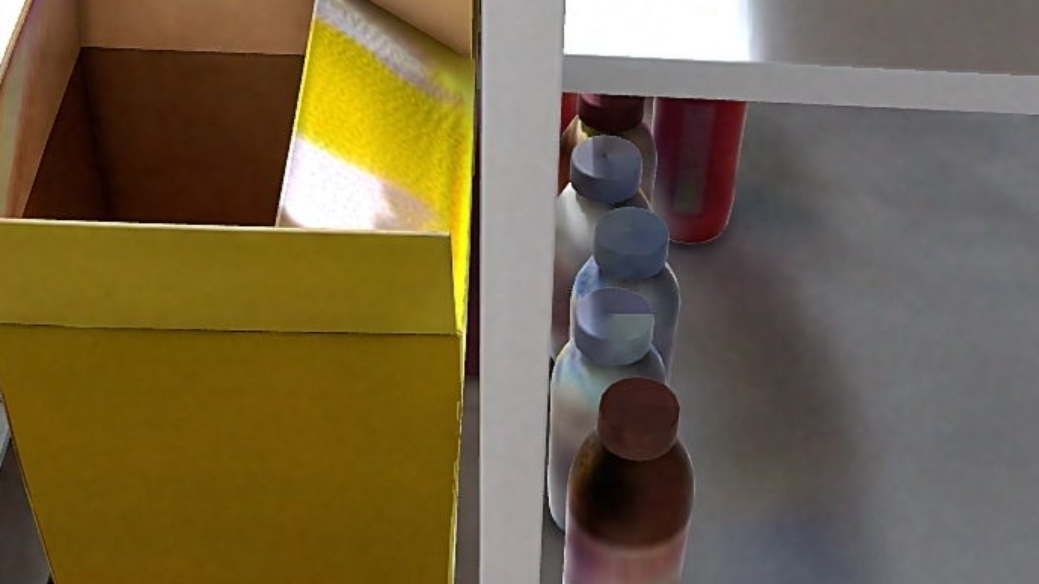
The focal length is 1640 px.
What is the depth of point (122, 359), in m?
0.723
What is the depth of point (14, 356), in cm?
72.0
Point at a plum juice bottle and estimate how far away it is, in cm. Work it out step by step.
Pixel: (628, 568)
Edges: (565, 519), (687, 537)
Apparent size = sqrt((687 - 565)^2 + (537 - 519)^2) = 123 px
Real size ≈ 6.4 cm
Depth = focal length * real size / apparent size = 1640 * 6.4 / 123 = 85.3 cm
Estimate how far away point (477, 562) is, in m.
1.562
